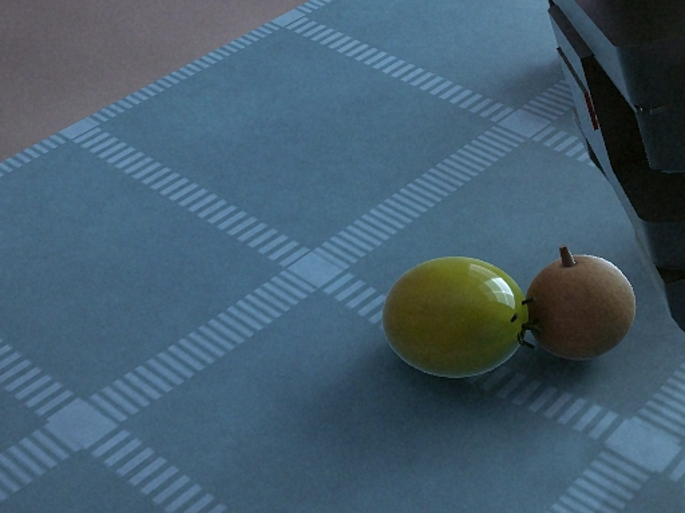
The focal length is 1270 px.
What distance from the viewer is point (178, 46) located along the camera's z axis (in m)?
1.642

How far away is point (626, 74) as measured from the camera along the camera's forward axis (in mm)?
124

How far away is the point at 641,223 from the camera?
0.138 metres

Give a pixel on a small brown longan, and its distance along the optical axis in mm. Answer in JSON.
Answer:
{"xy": [577, 323], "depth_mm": 302}

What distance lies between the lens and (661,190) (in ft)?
0.471

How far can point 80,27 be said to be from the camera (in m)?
1.686

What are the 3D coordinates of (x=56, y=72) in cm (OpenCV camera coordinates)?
(-35.8, -23.1, 159.7)

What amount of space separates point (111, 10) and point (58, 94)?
21.5cm

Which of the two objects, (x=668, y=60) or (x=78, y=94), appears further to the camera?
(x=78, y=94)

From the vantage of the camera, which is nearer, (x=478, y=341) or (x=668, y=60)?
(x=668, y=60)

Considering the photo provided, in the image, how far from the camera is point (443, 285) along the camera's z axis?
0.992 ft

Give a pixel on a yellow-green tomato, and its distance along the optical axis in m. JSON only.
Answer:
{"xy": [464, 338], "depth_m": 0.297}

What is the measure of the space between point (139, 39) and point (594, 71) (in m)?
1.555

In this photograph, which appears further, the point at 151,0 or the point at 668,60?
the point at 151,0

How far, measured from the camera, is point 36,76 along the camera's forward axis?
159.1 cm

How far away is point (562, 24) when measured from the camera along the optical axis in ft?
0.578

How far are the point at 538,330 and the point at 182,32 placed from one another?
142.4cm

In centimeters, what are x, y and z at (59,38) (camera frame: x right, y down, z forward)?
(-37.0, -28.6, 166.5)

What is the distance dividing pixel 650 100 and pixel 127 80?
4.918ft
